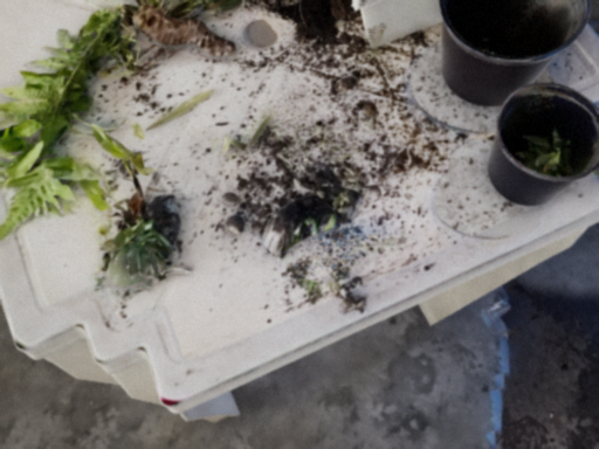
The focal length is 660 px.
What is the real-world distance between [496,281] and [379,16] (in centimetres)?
47.7

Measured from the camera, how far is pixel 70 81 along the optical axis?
0.699m

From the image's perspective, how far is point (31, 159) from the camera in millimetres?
673

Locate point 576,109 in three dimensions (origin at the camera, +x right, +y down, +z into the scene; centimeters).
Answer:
(26.2, -10.9, 62.5)

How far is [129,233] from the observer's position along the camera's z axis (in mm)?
599

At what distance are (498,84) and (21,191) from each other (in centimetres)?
49.2

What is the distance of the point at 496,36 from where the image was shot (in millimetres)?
740

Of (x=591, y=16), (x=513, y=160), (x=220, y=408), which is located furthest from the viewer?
(x=591, y=16)

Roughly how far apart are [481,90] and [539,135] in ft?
0.242

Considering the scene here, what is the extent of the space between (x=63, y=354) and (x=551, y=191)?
0.503 metres

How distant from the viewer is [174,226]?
0.647m

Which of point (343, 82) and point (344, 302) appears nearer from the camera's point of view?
point (344, 302)

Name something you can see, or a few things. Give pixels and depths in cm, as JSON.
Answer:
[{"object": "small uprooted plant", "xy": [126, 264], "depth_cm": 59.7}, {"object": "uprooted fern", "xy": [42, 111], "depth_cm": 67.8}]

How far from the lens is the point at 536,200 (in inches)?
25.23

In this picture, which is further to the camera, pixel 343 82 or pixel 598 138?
pixel 343 82

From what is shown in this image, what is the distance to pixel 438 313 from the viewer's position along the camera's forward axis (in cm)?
126.1

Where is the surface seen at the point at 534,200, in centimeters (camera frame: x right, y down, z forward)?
(22.8, -2.3, 64.1)

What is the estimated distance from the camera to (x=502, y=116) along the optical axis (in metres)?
0.615
